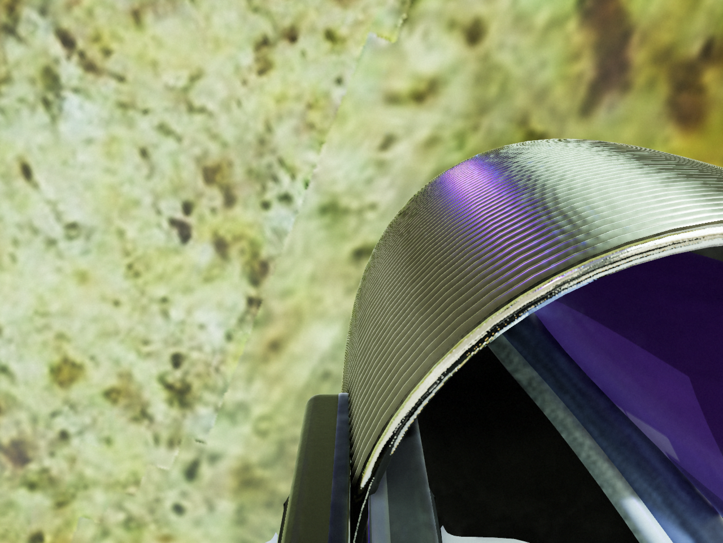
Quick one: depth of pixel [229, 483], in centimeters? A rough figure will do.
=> approx. 21 cm
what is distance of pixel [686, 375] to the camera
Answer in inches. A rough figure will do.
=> approx. 3 in
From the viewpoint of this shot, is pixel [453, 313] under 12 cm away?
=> yes
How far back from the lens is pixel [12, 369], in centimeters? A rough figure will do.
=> approx. 20 cm
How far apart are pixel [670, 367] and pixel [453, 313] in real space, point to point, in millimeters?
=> approx. 43 mm
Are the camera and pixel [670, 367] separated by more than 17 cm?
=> no
